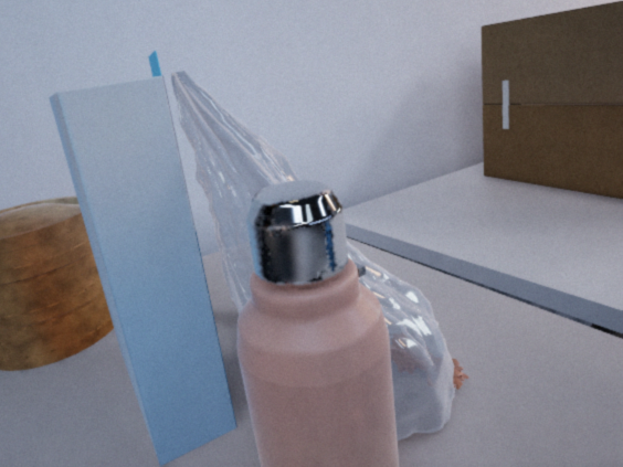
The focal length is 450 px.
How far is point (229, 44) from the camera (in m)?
0.686
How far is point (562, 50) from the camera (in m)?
0.698
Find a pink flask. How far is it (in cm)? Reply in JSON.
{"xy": [310, 372], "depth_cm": 21.0}
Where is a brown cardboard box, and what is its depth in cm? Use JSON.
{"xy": [517, 62], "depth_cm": 77.1}
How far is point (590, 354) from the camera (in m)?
0.376
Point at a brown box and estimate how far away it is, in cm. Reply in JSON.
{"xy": [511, 152], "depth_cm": 82.5}
